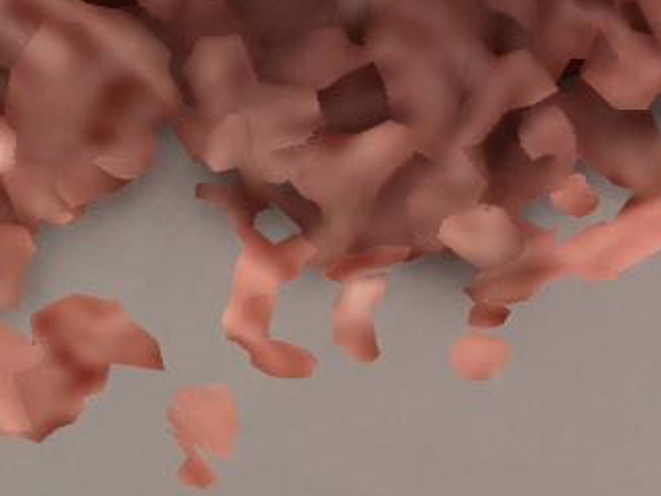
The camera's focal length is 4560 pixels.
Query: From this vantage point, how far off is the point at 118,23? Measure in mm. Leave out the unit.
Result: 525
Query: I'd like the distance from the camera to the point at 574,147. Measure in mm. Leave out the unit.
Result: 522
Query: For this image, is the point at 153,137 less than 300 mm away from the camera?
Result: Nope.
Query: Give me the depth of the point at 391,379. Measure in mm. Leave out the unit.
Result: 507
Query: How long would a straight line from the point at 118,23 to the point at 391,379 be? Measure in mm. Leave out the unit.
Result: 54
Query: What distance is the point at 442,403 from the camera at? Measure in mm. Leave out the unit.
Result: 506
Query: Where along the depth axis is the point at 245,161, counting from the camera? Measure in mm. Leave out the unit.
Result: 516
Query: Need depth of the point at 542,385 from the camera. Measure in mm. Leave out the unit.
Result: 508
